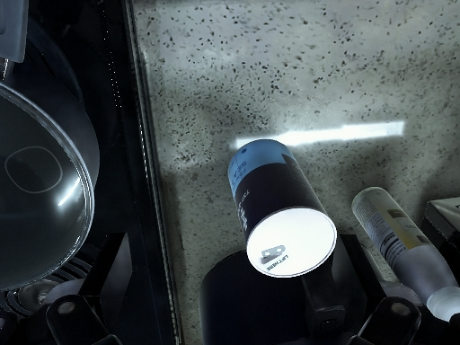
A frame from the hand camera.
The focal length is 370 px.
How far away from the fingertips is the blue salt canister at pixel (274, 190)? Report lengths in inches. Tell me briefly.
Close to 8 inches.
Give the two-axis move, ignoring depth, that centers the gripper on the spot at (109, 104). Report lengths in inches. Tell me briefly.
I'd say 4 inches to the left and 0 inches up.
how far to the grey pot at pixel (62, 100) from gripper tips in each direction
Report lengths in inches. Tell me briefly.
5 inches to the left, 1 inch up and 6 inches forward, relative to the hand.
Required end-effector translation to the spot at (32, 88)? Report lengths in inches. Tell me briefly.
It's 6 inches to the left, 1 inch up and 5 inches forward.
The spot at (76, 170) closer than 14 inches to the fingertips? Reply YES or NO.
YES
how far do the fingers have to go forward to get to the spot at (109, 104)
Report lengths in inches. Tell me briefly.
The spot at (109, 104) is 8 inches ahead.
